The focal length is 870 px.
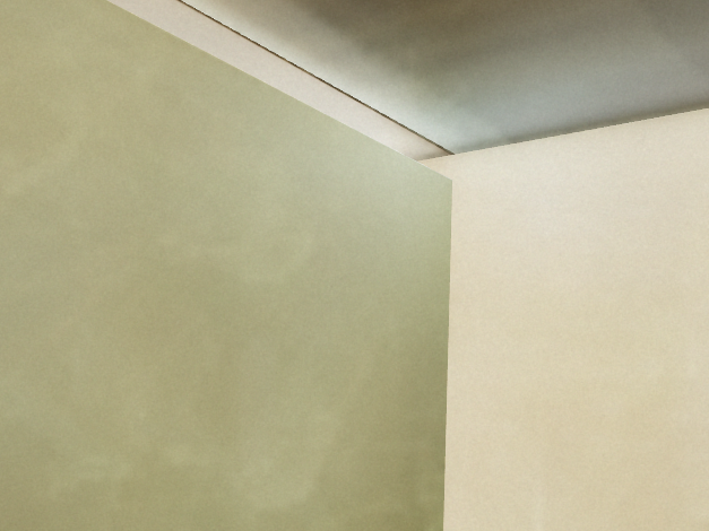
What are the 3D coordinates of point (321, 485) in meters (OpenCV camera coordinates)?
(-0.017, 0.125, 0.527)

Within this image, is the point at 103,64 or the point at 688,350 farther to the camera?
the point at 688,350

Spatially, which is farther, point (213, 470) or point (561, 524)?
point (561, 524)

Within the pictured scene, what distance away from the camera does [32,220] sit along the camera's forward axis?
39.3 cm

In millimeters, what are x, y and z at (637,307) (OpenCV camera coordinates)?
(187, 28, 564)

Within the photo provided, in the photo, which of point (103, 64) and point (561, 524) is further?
point (561, 524)

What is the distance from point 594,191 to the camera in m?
0.599

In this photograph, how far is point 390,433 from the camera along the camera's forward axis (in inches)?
23.00

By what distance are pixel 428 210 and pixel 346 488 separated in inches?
8.17

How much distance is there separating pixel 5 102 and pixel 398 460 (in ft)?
1.096

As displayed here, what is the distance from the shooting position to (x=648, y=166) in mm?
576

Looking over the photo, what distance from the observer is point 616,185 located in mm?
589

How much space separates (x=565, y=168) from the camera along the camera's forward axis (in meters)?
0.616

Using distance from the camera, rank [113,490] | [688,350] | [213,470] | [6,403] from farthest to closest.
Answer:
[688,350], [213,470], [113,490], [6,403]

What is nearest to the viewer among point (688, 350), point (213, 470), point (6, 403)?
point (6, 403)

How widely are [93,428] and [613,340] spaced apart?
0.327 metres

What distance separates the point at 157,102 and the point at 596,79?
270 millimetres

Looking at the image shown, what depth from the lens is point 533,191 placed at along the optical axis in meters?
0.629

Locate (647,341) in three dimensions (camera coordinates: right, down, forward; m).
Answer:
(0.191, 0.050, 0.556)

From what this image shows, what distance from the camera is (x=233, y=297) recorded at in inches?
18.99

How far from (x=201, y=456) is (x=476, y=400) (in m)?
0.233

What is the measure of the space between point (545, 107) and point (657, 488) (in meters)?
0.258

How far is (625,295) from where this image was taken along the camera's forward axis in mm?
571
